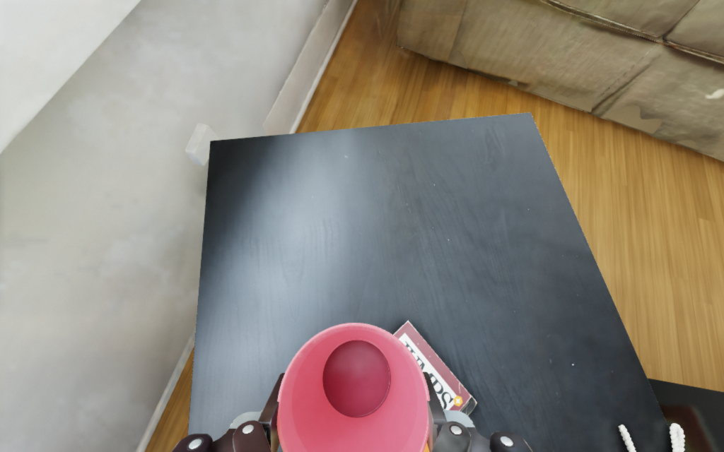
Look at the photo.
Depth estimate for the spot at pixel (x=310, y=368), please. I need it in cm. About 17.5 centimetres
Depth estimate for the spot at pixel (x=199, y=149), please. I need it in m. About 0.545 metres
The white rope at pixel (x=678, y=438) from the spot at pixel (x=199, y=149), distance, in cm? About 83.0 centimetres
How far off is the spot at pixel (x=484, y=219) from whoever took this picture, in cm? About 39.8 centimetres
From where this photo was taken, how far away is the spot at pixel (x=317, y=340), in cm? About 14.8 centimetres
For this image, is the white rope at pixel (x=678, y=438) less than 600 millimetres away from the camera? Yes
